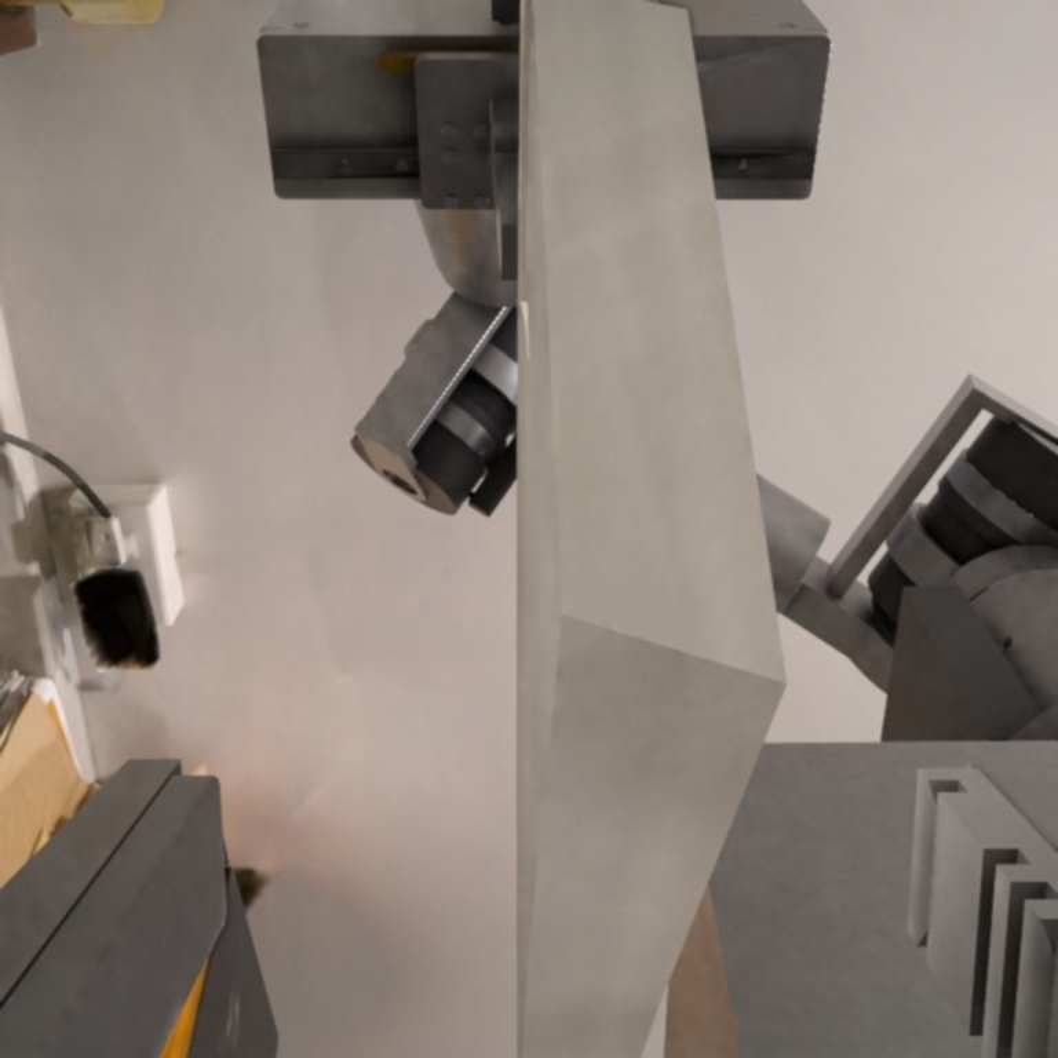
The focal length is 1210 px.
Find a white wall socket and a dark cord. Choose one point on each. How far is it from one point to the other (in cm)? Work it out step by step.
White wall socket: at (132, 554), depth ≈ 104.6 cm
Dark cord: at (94, 503), depth ≈ 100.5 cm
Difference in the image plane ≈ 4.7 cm
Depth difference = 104.6 - 100.5 = 4.1 cm
Straight-line distance = sqrt(difference in the image plane^2 + depth difference^2) = sqrt(4.7^2 + 4.1^2) = 6.2 cm
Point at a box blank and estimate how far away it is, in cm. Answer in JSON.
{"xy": [644, 575], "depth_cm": 5.2}
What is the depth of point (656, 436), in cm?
5.7
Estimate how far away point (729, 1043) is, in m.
0.309
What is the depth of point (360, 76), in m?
0.312
